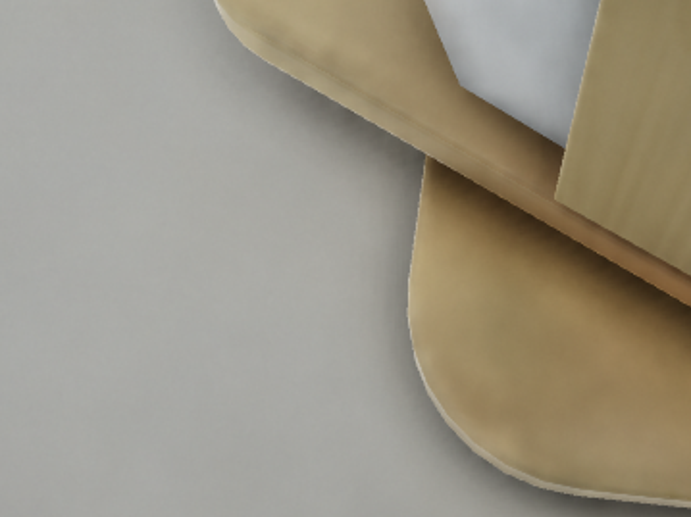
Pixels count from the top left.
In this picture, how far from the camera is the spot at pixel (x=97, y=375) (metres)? 0.136 metres.
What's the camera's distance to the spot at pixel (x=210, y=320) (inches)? 5.4 inches.
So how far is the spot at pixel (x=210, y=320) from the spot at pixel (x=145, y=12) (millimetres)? 63 millimetres.
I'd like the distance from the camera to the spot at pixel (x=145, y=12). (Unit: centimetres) 16.3 centimetres.
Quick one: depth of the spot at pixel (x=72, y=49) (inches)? 6.4 inches.
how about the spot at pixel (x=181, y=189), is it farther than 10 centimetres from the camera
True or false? True.
